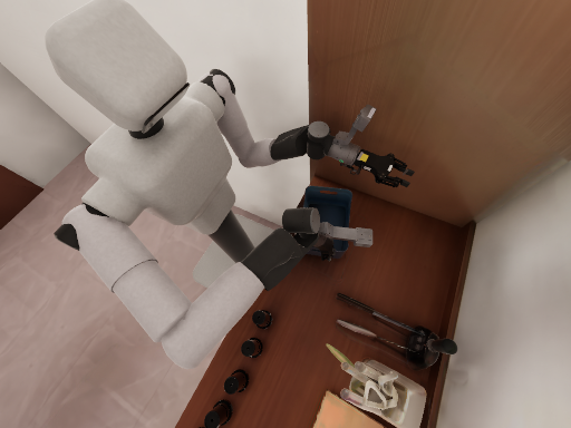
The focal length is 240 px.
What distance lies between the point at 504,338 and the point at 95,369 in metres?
1.98

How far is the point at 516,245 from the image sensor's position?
1.891ft

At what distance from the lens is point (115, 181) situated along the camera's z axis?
47.2 cm

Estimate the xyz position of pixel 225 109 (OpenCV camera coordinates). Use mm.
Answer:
(-163, -285, 657)

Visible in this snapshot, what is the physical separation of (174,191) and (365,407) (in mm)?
578

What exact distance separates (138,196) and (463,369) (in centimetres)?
84.0

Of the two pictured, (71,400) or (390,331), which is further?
(71,400)

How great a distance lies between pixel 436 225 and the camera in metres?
0.88

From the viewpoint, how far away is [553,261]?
1.504 feet

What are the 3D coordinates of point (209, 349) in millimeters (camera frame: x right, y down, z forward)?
(-133, 237, 420)

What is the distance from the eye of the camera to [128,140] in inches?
19.37

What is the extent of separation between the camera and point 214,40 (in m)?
0.71

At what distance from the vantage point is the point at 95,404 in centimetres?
136.8

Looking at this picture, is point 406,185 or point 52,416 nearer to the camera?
point 406,185

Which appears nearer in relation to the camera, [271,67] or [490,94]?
[490,94]

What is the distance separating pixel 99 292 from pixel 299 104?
1846mm

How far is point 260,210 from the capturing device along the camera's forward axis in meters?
1.70

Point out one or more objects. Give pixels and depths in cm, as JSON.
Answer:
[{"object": "black cylinder", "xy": [215, 414], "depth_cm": 61.1}, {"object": "dark handled knife", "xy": [357, 304], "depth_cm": 74.4}, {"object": "black knife stand", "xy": [425, 360], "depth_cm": 62.1}, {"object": "white kitchen scissors", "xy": [368, 385], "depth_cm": 44.0}]
